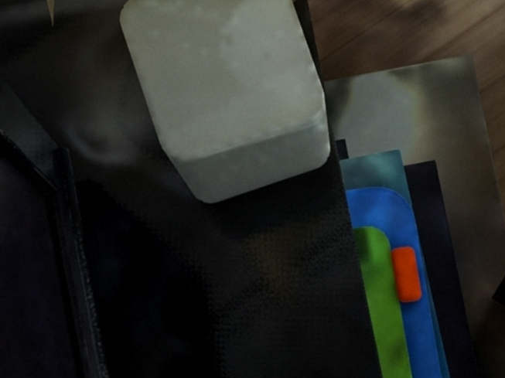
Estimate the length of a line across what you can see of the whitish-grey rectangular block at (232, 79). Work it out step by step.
True span ≈ 9.8 cm
Endpoints: (148, 108), (310, 54)
Span in pixels = √((310 - 148)² + (108 - 54)²) = 171 px
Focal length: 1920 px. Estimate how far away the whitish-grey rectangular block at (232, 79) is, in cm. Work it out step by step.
Depth = focal length · true span / span in pixels = 1920 · 9.8 / 171 = 110.0 cm
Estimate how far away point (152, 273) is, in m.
1.287
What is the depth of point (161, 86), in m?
1.102
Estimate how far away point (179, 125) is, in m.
1.098
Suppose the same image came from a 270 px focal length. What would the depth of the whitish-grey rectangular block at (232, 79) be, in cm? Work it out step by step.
Depth = focal length · true span / span in pixels = 270 · 9.8 / 171 = 15.5 cm
